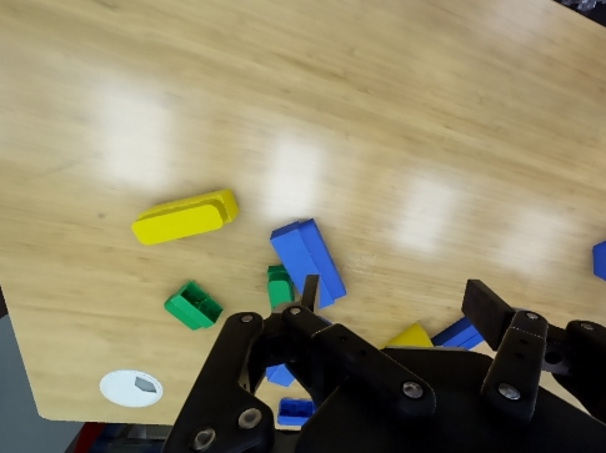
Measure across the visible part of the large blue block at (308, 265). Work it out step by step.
Real size ≈ 12.9 cm
Endpoints: (289, 224), (327, 306)
Size in pixels = √((327 - 289)² + (306 - 224)²) = 90 px
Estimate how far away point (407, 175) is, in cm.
34.7
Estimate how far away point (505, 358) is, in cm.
8.1
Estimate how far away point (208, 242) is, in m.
0.355
